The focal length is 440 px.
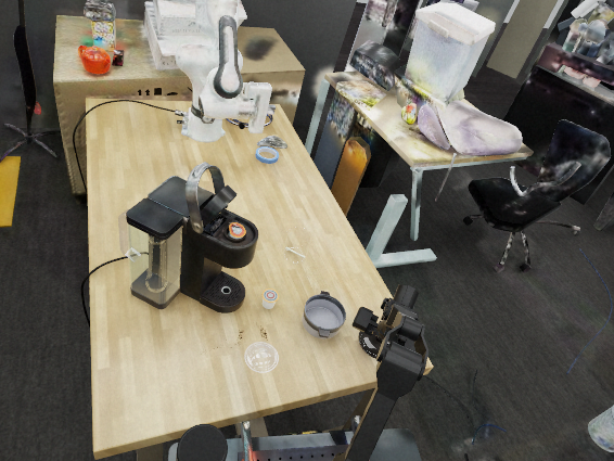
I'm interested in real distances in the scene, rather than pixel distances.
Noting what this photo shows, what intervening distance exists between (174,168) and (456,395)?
5.320 ft

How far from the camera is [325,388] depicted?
3.848 ft

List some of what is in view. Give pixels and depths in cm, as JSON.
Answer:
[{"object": "clear plastic lid", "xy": [256, 356], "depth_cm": 116.9}, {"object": "black coffee maker", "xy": [197, 258], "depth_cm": 116.0}, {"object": "grey round pot", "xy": [322, 316], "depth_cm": 133.9}, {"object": "white jug", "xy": [605, 432], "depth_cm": 200.5}, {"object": "red container", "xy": [91, 62], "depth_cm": 188.4}]

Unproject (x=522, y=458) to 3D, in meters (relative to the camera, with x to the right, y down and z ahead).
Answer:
(0.927, 0.981, 1.929)

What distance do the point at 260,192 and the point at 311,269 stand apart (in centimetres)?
41.2

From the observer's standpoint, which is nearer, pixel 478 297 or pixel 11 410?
pixel 11 410

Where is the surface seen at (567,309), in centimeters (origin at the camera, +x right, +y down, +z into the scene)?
(157.6, 47.8, 269.2)

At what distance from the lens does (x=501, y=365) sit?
227.0 centimetres

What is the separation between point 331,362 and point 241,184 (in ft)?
2.61

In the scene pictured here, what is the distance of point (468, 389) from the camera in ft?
6.94

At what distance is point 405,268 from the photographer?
262.7cm

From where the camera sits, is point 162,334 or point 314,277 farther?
point 314,277

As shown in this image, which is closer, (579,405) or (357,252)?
(357,252)

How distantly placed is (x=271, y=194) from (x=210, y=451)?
60.32 inches

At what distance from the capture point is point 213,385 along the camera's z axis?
1.11 m

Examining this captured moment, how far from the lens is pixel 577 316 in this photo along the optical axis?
8.760 feet

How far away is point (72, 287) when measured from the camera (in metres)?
2.02

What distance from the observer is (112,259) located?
131.4 centimetres
